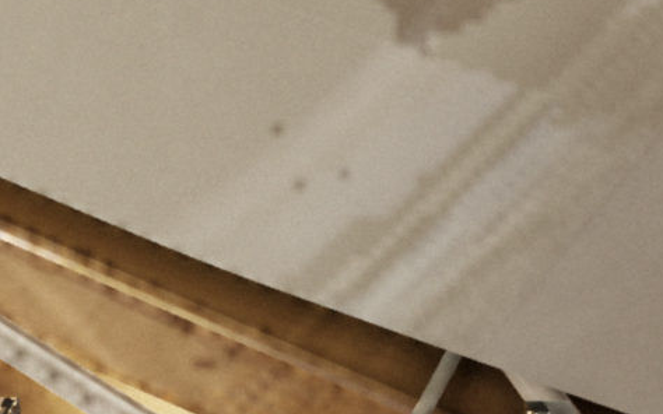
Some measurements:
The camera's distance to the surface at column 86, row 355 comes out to 32 cm.
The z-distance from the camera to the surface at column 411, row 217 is 26 cm.
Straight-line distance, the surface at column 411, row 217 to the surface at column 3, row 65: 9 cm.
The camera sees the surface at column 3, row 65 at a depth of 27 cm.
